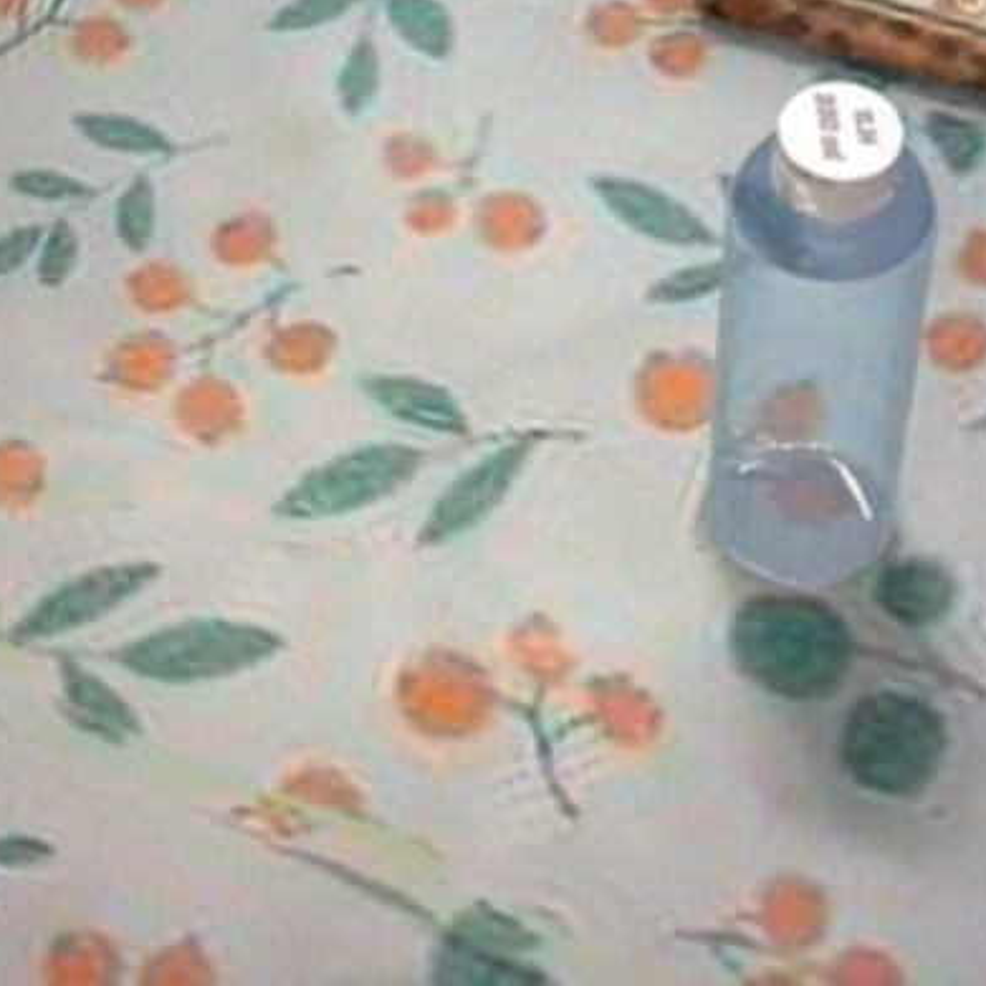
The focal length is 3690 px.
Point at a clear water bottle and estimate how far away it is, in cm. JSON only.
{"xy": [820, 309], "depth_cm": 90.6}
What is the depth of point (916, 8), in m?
1.108
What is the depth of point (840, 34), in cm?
112.0
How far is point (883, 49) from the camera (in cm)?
111.9
